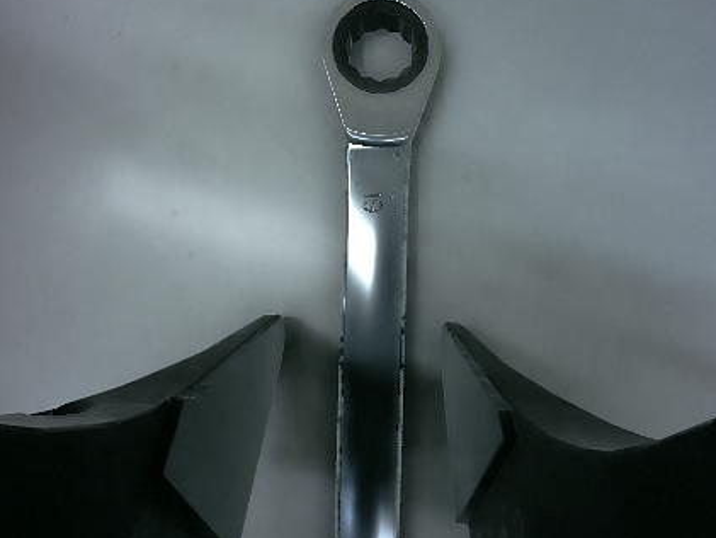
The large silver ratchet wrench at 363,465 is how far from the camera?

~146 millimeters.

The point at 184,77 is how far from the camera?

~161 millimeters.

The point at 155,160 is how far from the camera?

~161 millimeters.

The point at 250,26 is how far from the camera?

~160 millimeters.

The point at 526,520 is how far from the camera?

~76 millimeters.

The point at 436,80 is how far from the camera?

~155 millimeters.

